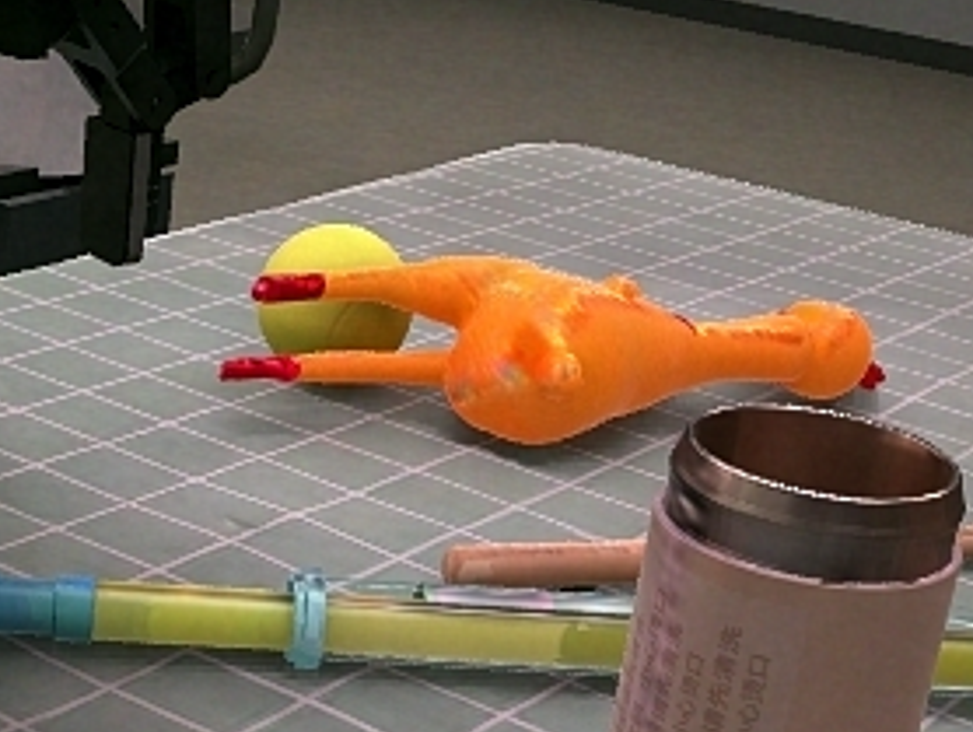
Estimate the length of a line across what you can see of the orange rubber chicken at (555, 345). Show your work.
Actual span: about 6.9 cm
Edges: (542, 444), (565, 273)
Span in pixels = sqrt((565 - 542)^2 + (444 - 273)^2) = 173 px
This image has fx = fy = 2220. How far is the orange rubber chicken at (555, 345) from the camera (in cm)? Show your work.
Depth = focal length * actual span / span in pixels = 2220 * 6.9 / 173 = 88.5 cm
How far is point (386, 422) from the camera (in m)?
0.923
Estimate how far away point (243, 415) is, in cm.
91.4
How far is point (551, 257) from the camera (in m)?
1.191
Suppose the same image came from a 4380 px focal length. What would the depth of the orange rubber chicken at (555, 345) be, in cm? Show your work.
Depth = focal length * actual span / span in pixels = 4380 * 6.9 / 173 = 174.7 cm
